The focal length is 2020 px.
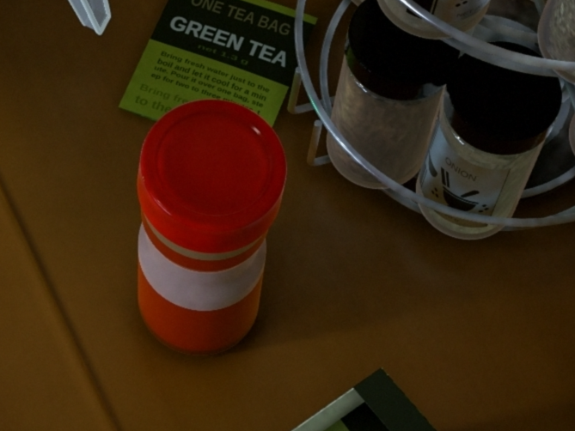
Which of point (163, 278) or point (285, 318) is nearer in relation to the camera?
point (163, 278)

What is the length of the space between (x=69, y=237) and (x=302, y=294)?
0.101 m

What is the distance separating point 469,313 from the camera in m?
0.850

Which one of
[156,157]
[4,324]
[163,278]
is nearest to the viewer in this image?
[156,157]

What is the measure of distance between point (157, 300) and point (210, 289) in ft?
0.102

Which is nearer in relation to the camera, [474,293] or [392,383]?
[392,383]

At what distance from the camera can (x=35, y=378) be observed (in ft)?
2.685

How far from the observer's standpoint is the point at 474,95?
776 mm

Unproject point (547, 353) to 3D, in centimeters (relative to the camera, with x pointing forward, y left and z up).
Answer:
(84.5, -10.9, -5.8)

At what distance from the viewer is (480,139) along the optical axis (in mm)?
773

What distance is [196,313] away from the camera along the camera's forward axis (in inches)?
30.86

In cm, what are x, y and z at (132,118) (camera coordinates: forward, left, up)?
(87.7, 6.7, 4.2)

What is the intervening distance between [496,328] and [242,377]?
109mm

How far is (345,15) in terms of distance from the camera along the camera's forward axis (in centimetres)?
91.2

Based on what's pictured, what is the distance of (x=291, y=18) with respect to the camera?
0.905 metres

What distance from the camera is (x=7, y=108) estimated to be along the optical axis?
87.4 cm

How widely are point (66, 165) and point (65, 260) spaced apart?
45 mm

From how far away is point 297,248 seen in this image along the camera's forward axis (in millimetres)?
856

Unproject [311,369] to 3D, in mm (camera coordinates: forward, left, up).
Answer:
(832, -10, -63)

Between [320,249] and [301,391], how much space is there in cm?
6.6

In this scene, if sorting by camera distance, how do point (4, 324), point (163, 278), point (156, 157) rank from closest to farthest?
point (156, 157)
point (163, 278)
point (4, 324)

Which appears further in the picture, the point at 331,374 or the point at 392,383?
the point at 331,374

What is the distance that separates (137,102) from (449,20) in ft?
0.648
